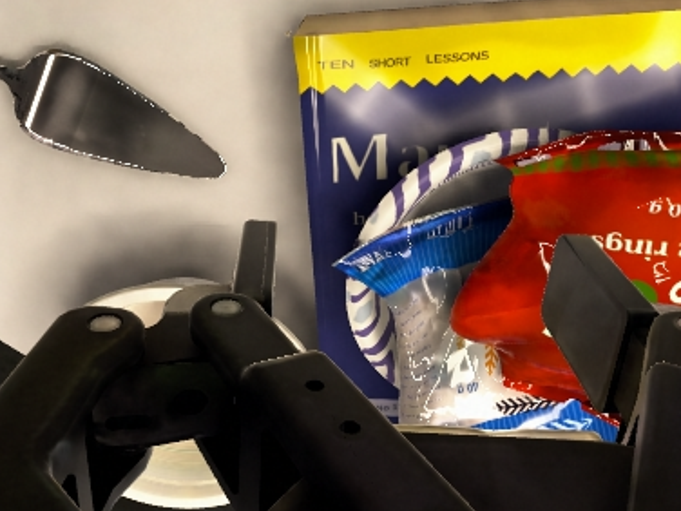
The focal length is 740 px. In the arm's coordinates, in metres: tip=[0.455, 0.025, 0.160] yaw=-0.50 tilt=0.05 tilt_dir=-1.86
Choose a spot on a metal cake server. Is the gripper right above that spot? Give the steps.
Metal cake server: at (96, 98)
Where the gripper would land: (350, 58)
Gap right in the picture ≈ -0.121 m
Gap up in the picture ≈ -0.034 m
Picture right, in the arm's axes = (cos(yaw), sin(yaw)) = (cos(-0.50), sin(-0.50)) = (0.878, -0.479)
Picture up, in the arm's axes = (-sin(yaw), cos(yaw)) = (0.479, 0.878)
Move = gap right × picture right + gap up × picture up = -0.121 × (0.878, -0.479) + (-0.034) × (0.479, 0.878) = (-0.123, 0.028) m
Goal = tip + move = (0.455, 0.025) + (-0.123, 0.028) = (0.332, 0.053) m
Length of the move = √((-0.123)² + 0.028²) = 0.126 m
Lined up (within 0.02 m)? 0.126 ≥ 0.02, so no
